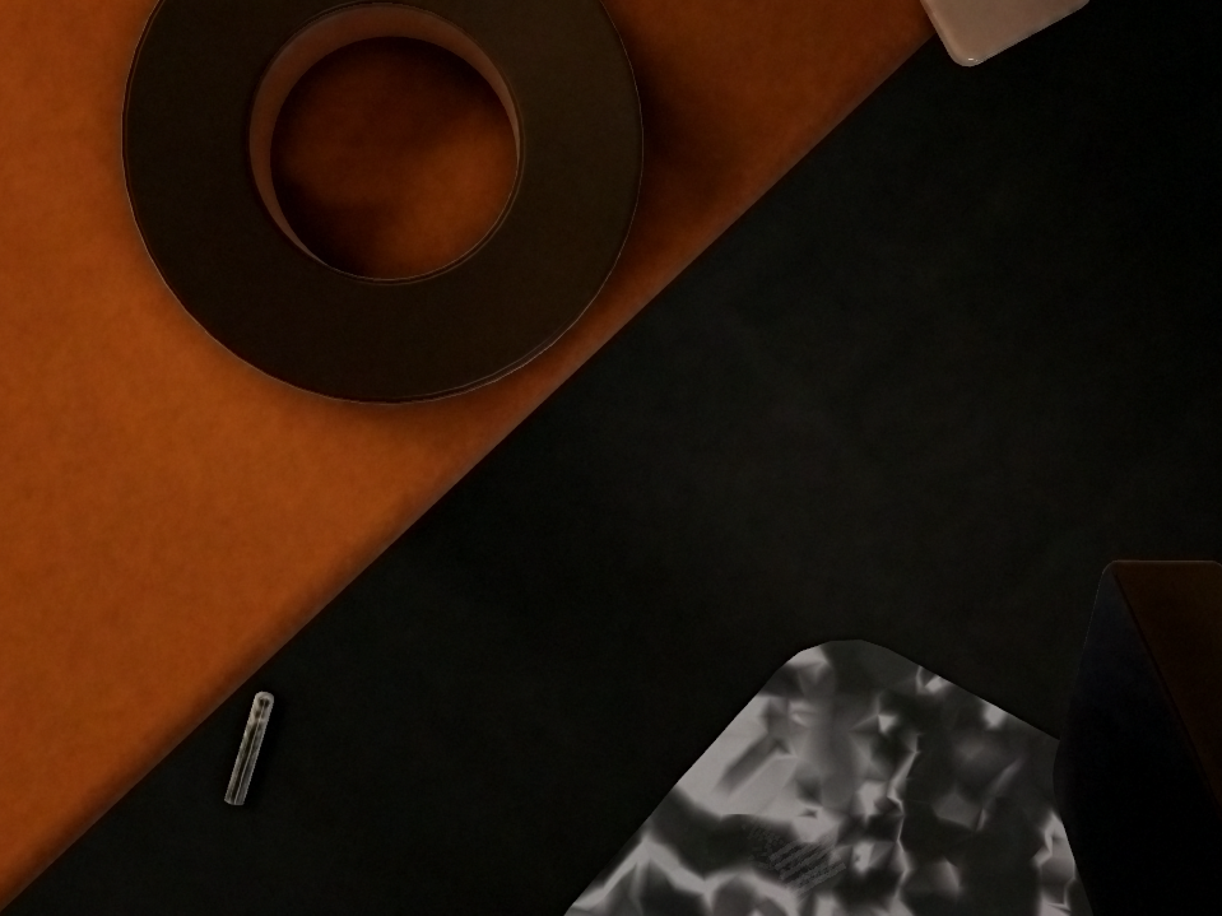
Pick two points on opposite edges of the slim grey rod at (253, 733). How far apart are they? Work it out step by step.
Real size ≈ 6.1 cm
Endpoints: (233, 804), (266, 692)
Size in pixels = √((266 - 233)² + (804 - 692)²) = 117 px
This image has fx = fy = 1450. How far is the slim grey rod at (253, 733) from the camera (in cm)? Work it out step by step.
Distance = focal length × real size / size in pixels = 1450 × 6.1 / 117 = 75.6 cm
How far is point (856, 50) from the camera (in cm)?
20.5
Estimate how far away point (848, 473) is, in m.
0.777
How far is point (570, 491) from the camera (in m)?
0.768
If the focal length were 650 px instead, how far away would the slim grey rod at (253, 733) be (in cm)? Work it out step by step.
Distance = focal length × real size / size in pixels = 650 × 6.1 / 117 = 33.9 cm
